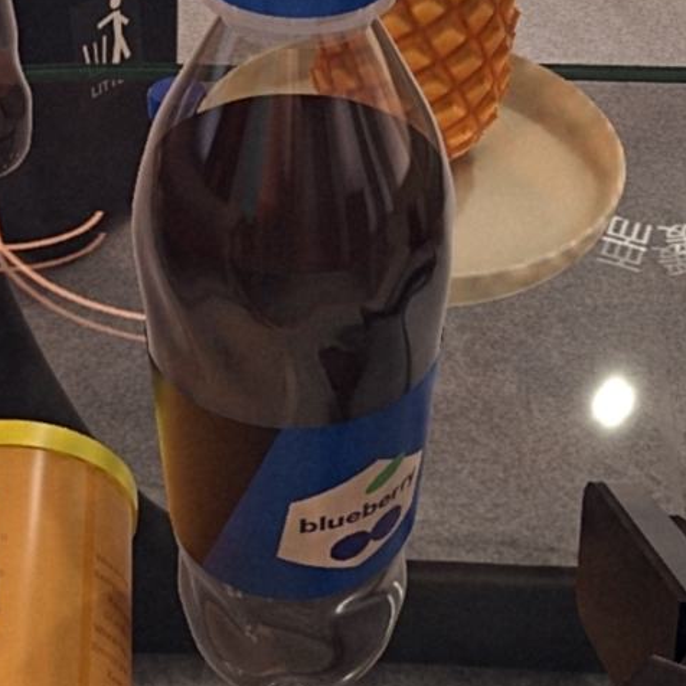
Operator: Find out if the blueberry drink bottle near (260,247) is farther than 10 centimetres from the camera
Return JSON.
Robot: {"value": true}
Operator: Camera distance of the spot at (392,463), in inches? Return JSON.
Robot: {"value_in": 8.5}
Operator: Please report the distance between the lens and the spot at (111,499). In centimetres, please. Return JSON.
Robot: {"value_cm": 27.8}
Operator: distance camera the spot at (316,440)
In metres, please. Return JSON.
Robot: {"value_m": 0.199}
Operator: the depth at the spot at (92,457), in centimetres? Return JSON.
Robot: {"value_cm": 27.6}
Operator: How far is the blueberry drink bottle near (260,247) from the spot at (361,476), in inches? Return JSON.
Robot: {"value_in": 2.5}
